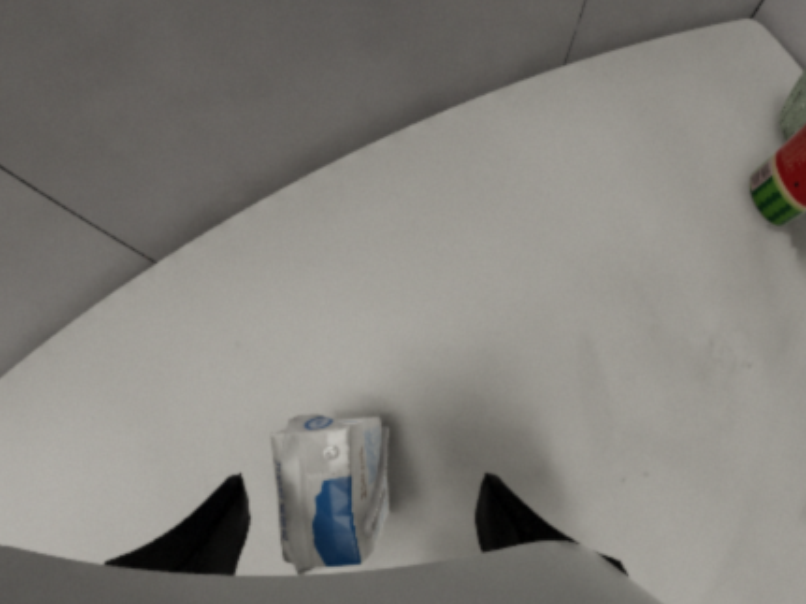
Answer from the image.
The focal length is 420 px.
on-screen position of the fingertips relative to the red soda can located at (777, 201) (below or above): Below.
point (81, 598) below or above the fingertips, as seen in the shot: Below.
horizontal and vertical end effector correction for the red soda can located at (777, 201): 13.5 inches right, then 5.3 inches up.
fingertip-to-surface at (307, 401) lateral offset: 1.4 inches left.
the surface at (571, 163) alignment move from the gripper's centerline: 6.4 inches right, then 5.4 inches up.
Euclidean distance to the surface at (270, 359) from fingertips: 6.3 inches.
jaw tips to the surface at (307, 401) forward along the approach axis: 5.1 inches.
